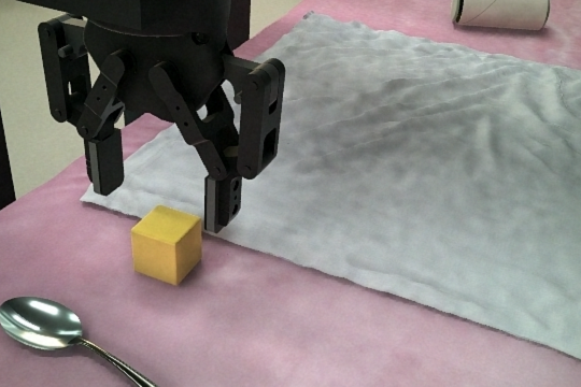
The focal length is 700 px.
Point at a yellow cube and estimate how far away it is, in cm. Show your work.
Position in the image: (180, 234)
Opposite edges: (155, 278), (177, 210)
Size in the image = √((177 - 155)² + (278 - 210)²) = 71 px
Physical size ≈ 4.3 cm
Depth = focal length · physical size / size in the image = 700 · 4.3 / 71 = 42.4 cm
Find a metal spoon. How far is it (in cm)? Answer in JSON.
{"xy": [42, 323], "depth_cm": 38.9}
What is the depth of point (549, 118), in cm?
64.6
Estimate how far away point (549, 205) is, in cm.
52.0
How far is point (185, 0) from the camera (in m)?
0.322
